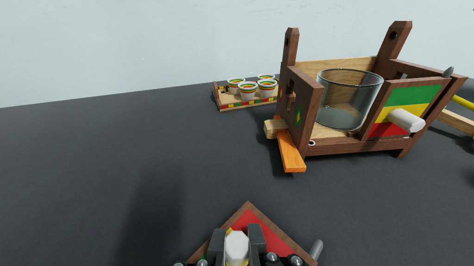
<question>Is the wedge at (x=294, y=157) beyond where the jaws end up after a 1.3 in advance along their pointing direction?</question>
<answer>Yes.</answer>
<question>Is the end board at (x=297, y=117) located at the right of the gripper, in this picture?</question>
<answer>Yes.</answer>
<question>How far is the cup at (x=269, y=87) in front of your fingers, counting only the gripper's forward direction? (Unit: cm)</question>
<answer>The cup at (x=269, y=87) is 21.0 cm ahead.</answer>
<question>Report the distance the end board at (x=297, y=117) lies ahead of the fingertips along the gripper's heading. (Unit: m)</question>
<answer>Looks like 0.069 m.</answer>
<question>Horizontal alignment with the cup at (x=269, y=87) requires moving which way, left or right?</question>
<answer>I'd say right.</answer>
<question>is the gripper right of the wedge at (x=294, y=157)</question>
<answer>No.</answer>
